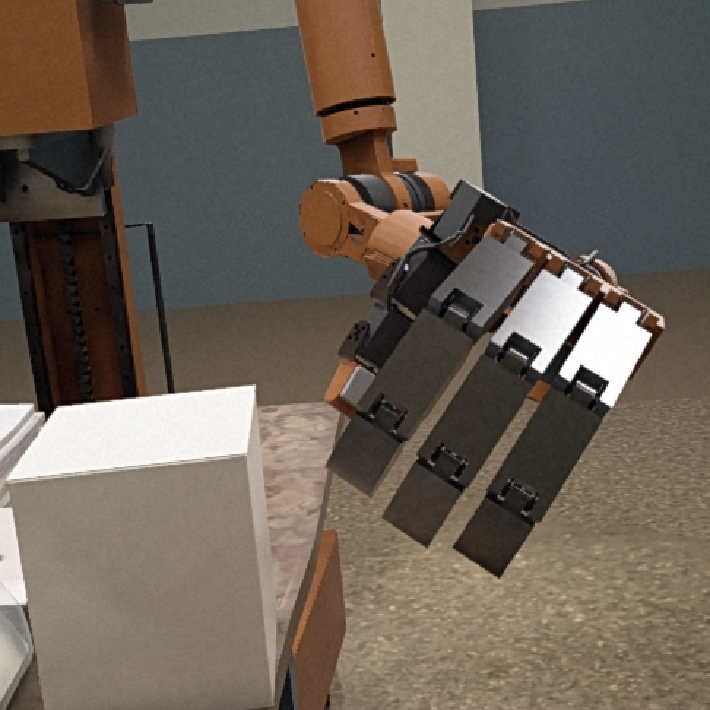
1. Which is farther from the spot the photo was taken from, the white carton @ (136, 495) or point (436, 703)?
Point (436, 703)
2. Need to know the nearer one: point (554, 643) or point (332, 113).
Point (332, 113)
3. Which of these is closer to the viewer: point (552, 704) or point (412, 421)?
Point (412, 421)
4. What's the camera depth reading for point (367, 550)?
2.50 metres
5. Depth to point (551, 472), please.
0.64 metres
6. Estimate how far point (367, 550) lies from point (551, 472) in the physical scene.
1.89 metres
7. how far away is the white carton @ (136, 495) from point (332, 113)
0.67 metres
